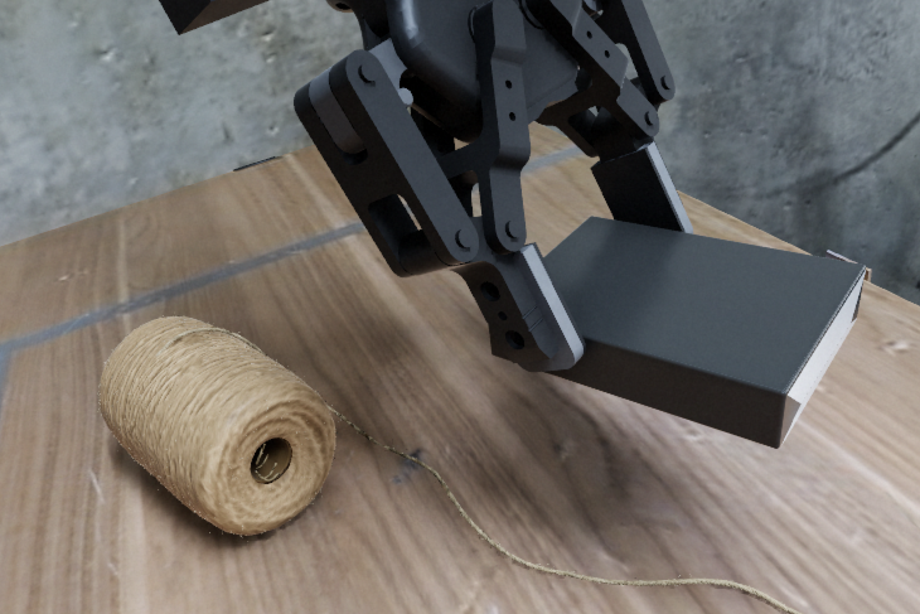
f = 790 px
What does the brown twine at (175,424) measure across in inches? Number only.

3

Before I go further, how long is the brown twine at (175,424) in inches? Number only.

5

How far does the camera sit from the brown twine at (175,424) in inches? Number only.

13

